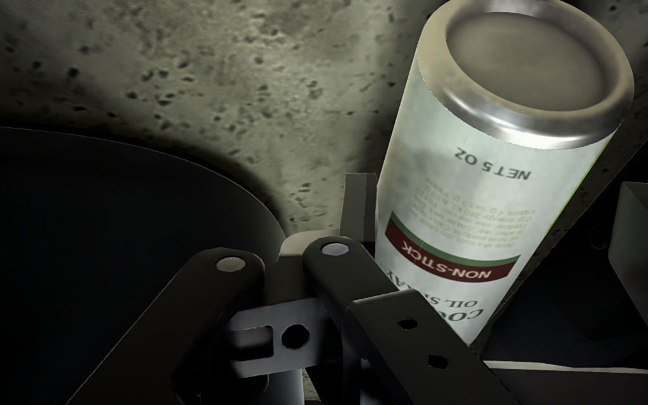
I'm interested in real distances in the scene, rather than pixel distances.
the spot at pixel (439, 198) to the spot at pixel (492, 267) straight line:
0.032 metres
depth of the spot at pixel (126, 242):
0.171 metres
camera range to the spot at pixel (624, 185):
0.153 metres
viewer distance to the spot at pixel (274, 321):
0.117 metres
the spot at pixel (439, 198) distance from viewpoint:
0.170 metres
the spot at pixel (191, 235) depth from viewpoint:
0.184 metres
the spot at pixel (492, 267) depth from viewpoint:
0.187 metres
the spot at pixel (504, 229) depth (from camera):
0.171 metres
